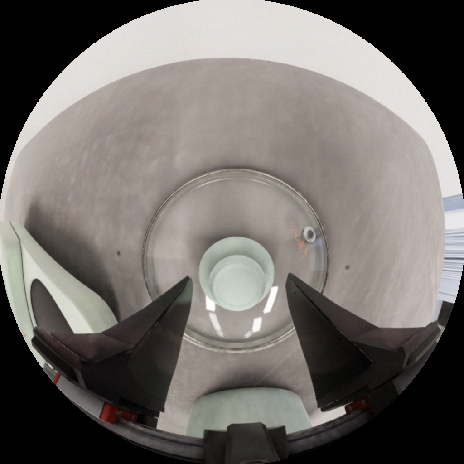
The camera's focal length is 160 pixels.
The along-axis distance from the fingertips to the point at (50,217) works out to 6 centimetres.
Reaching the point at (117,172) means the fingers travel 13 centimetres left, 7 centimetres up and 7 centimetres forward.
Aiming the tool tip at the point at (50,217) without moving forward requires 28 centimetres left and 4 centimetres up.
From the end effector fingertips to the point at (231,113) it is 16 centimetres.
